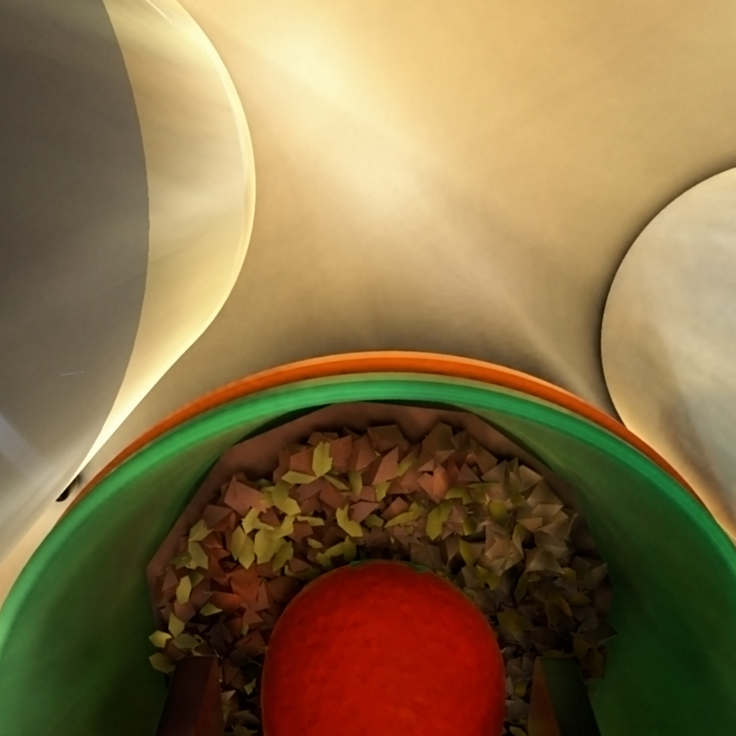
Pixel (x=260, y=125) lies at roughly 149 millimeters from the camera.
Pixel (x=280, y=563) lies at roughly 137 millimeters from the camera.
Pixel (x=385, y=712) lies at roughly 110 millimeters from the camera.
Pixel (x=308, y=659) lies at roughly 117 millimeters from the camera.
